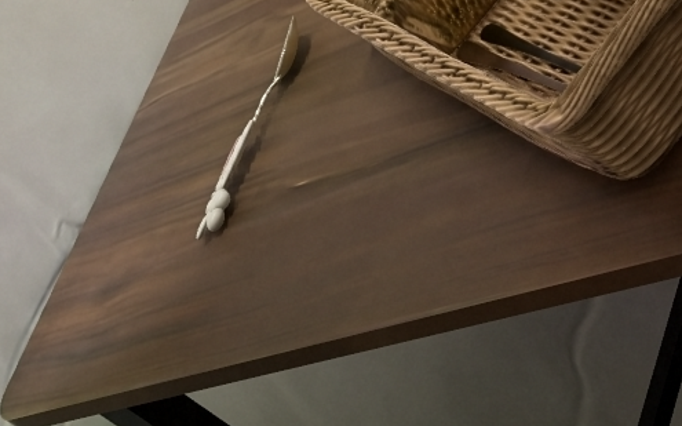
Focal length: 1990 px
Can you tell how far the rabbit-handled spoon at (212,224) is from the camera, in feet? Roughly is fine.
4 ft

Compute the depth of the spot at pixel (291,193) in camera coordinates. [feet] Roughly is fine.
4 ft

How far into the scene is the spot at pixel (214,17), counting from the camera, in feet? Roughly is fine.
5 ft

